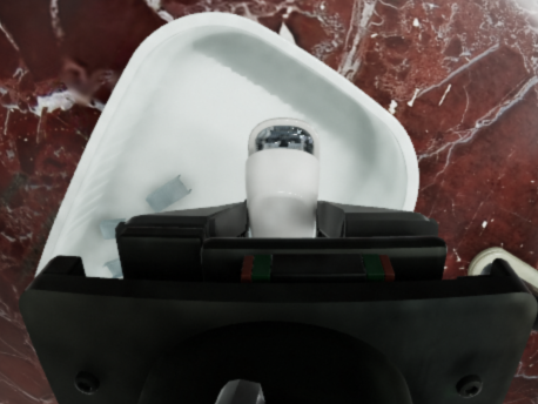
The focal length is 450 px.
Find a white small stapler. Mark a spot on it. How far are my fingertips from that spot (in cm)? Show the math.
Where the fingertips would meet: at (283, 217), depth ≈ 17.8 cm
White small stapler: at (273, 200), depth ≈ 14.3 cm
Forward = object depth - fingertip depth = 14.3 - 17.8 = -3.5 cm
Right of the fingertips ≈ -0.3 cm
Down from the fingertips ≈ -0.8 cm
Straight-line distance = √(forward² + right² + down²) = √((-3.5)² + (-0.3)² + (-0.8)²) = 3.6 cm
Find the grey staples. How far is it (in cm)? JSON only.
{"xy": [167, 194], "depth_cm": 28.5}
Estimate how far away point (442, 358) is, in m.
0.08
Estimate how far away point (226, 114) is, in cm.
27.2
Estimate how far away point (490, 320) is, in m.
0.07
